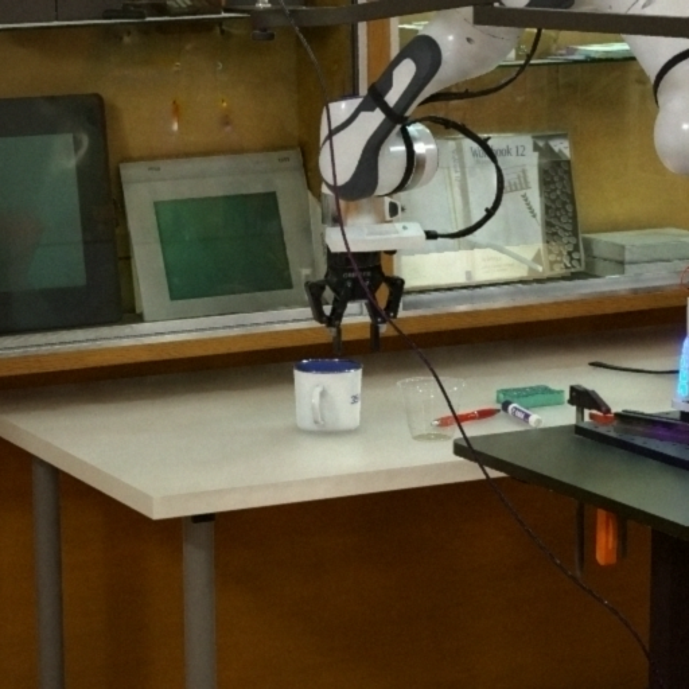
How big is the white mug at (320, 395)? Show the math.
Real span ~ 8.9 cm
Edge pixels: (296, 395), (360, 395)
Apparent span = 360 - 296 = 64 px
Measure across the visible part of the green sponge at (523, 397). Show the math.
Real span ~ 9.9 cm
Edge pixels: (496, 400), (565, 393)
Apparent span = sqrt((565 - 496)**2 + (400 - 393)**2) = 69 px
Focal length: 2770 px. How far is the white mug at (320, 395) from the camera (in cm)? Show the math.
Distance from the camera = focal length * real span / apparent span = 2770 * 8.9 / 64 = 385.2 cm
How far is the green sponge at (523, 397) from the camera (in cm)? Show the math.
Distance from the camera = focal length * real span / apparent span = 2770 * 9.9 / 69 = 397.4 cm
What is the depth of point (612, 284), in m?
4.343
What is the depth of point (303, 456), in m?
3.684
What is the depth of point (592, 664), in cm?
476.3
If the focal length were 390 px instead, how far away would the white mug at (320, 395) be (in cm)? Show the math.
Distance from the camera = focal length * real span / apparent span = 390 * 8.9 / 64 = 54.2 cm
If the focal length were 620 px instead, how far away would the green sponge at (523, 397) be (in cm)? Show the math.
Distance from the camera = focal length * real span / apparent span = 620 * 9.9 / 69 = 89.0 cm
